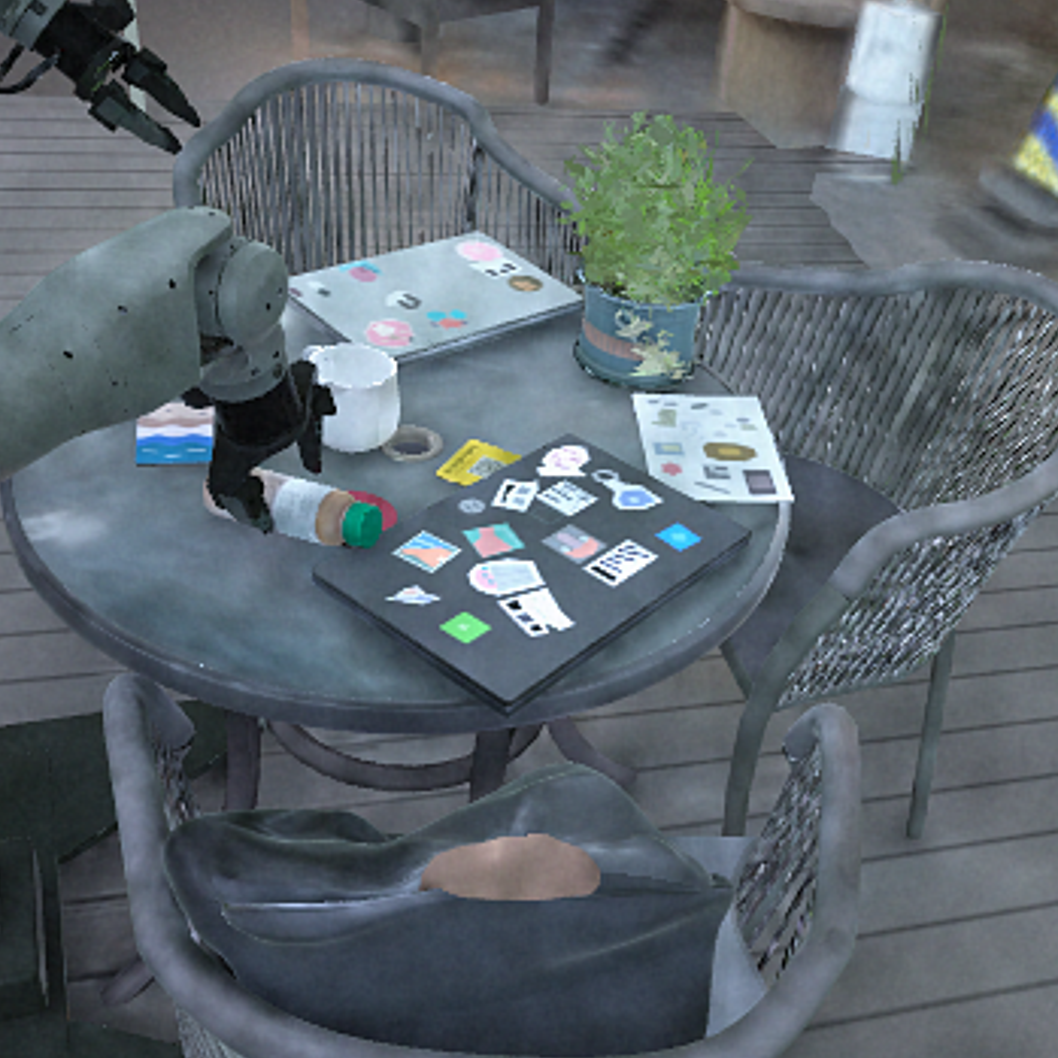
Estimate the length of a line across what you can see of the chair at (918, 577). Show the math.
Physical span: about 84.8 cm
Edge pixels: (918, 261), (918, 838)
Span in the image = 838 - 261 = 577 px
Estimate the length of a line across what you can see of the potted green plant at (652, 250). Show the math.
Physical span: about 18.0 cm
Edge pixels: (579, 257), (736, 242)
Span in the image = sqrt((736 - 579)^2 + (257 - 242)^2) = 158 px
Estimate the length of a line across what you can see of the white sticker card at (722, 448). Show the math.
Physical span: about 15.1 cm
Edge pixels: (643, 448), (776, 448)
Span in the image = 776 - 643 = 133 px
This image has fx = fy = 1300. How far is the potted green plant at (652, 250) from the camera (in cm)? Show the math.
Depth = focal length * physical span / span in the image = 1300 * 18.0 / 158 = 148.1 cm
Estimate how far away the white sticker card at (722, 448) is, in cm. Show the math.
Depth = focal length * physical span / span in the image = 1300 * 15.1 / 133 = 147.6 cm
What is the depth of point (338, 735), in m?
2.02
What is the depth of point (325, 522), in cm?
116.8
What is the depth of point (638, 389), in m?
1.51
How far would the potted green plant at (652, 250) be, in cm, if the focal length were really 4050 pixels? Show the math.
Depth = focal length * physical span / span in the image = 4050 * 18.0 / 158 = 461.4 cm
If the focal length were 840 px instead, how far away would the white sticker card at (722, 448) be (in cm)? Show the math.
Depth = focal length * physical span / span in the image = 840 * 15.1 / 133 = 95.4 cm
